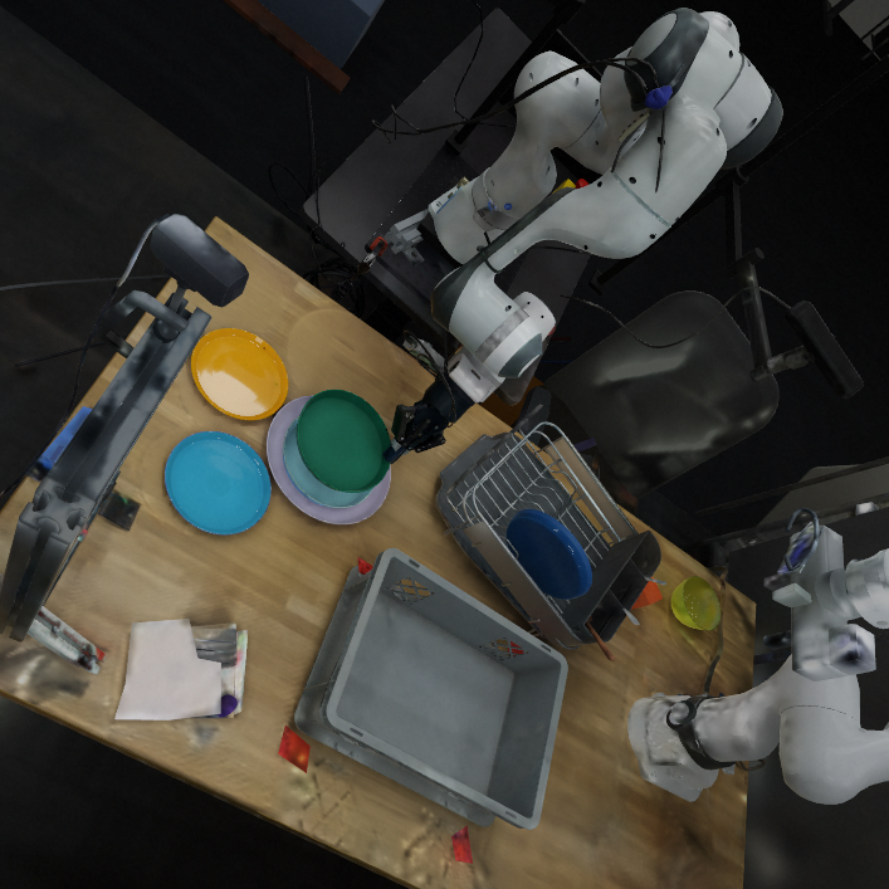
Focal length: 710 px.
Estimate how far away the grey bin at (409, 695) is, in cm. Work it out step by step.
Actual span: about 41.1 cm
Edge pixels: (327, 629), (553, 747)
Span in the image = sqrt((553 - 327)^2 + (747 - 629)^2) = 255 px
Depth = focal length * actual span / span in the image = 710 * 41.1 / 255 = 114.4 cm
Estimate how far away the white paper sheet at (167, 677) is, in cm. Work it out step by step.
Actual span: about 13.8 cm
Edge pixels: (167, 620), (167, 720)
Span in the image = 720 - 620 = 100 px
Depth = focal length * actual span / span in the image = 710 * 13.8 / 100 = 98.0 cm
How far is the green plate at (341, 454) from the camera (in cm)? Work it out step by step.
Actual span: about 17.9 cm
Edge pixels: (343, 389), (343, 491)
Span in the image = 491 - 389 = 102 px
Depth = focal length * actual span / span in the image = 710 * 17.9 / 102 = 124.6 cm
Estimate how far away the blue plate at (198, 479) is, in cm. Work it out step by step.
Actual span: about 17.7 cm
Edge pixels: (178, 443), (257, 523)
Span in the image = sqrt((257 - 178)^2 + (523 - 443)^2) = 112 px
Depth = focal length * actual span / span in the image = 710 * 17.7 / 112 = 112.2 cm
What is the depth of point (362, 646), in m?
1.177
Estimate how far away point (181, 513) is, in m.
1.092
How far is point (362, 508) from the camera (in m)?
1.270
